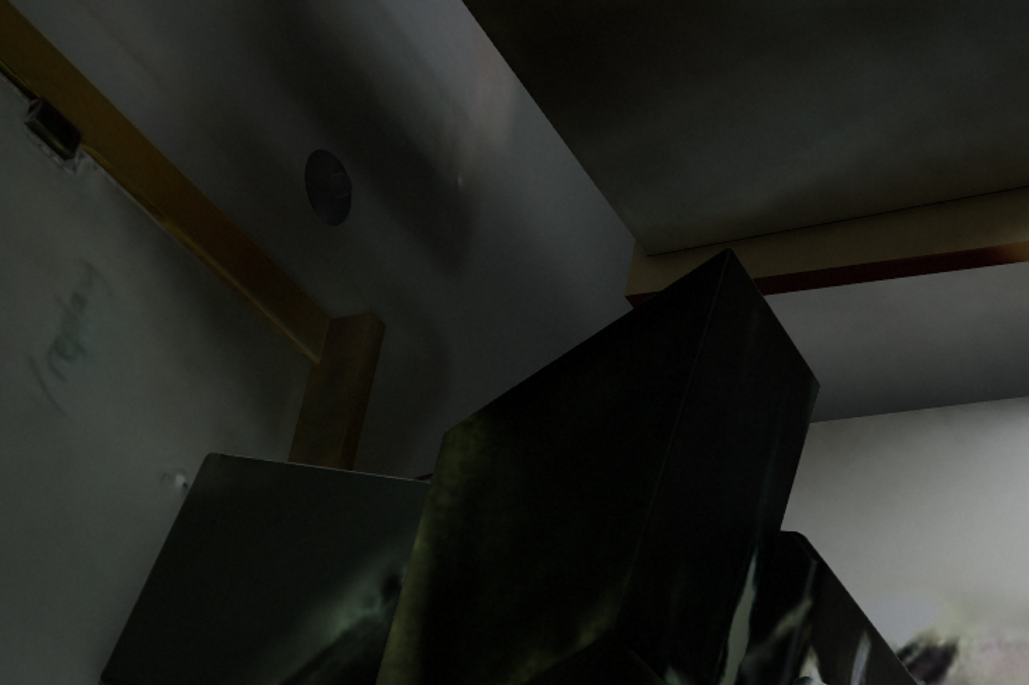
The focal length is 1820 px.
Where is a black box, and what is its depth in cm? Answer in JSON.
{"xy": [557, 503], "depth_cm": 114.0}
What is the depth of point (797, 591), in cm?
123.6
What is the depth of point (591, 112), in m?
1.558
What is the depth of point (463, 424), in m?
1.207
